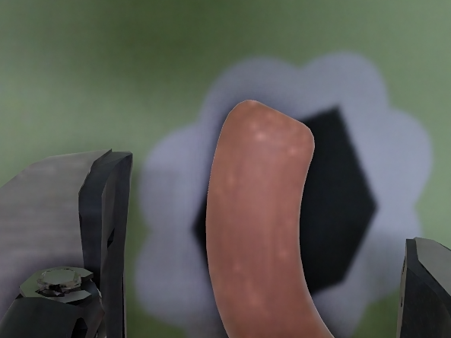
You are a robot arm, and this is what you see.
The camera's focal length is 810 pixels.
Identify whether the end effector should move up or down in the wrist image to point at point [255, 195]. Up
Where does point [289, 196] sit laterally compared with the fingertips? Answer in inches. Right by 0.2 inches
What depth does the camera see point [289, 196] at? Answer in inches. About 6.0 inches
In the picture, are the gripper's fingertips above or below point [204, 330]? Above
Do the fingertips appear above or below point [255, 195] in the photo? Below
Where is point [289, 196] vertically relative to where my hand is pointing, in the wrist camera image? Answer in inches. Up by 0.4 inches
